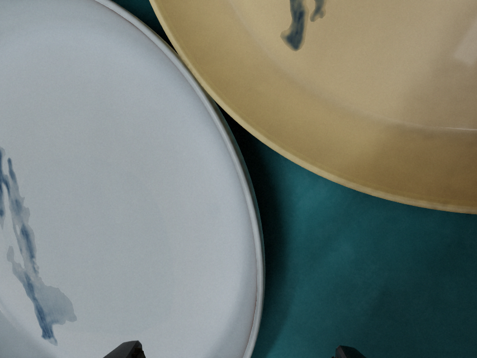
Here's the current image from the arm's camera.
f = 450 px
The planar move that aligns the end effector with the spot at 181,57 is 2cm to the left and 6cm up.
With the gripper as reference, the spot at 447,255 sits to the right.
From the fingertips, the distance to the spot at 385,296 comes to 7cm.
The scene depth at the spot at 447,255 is 13cm.
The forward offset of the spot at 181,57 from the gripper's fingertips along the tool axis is 6cm.
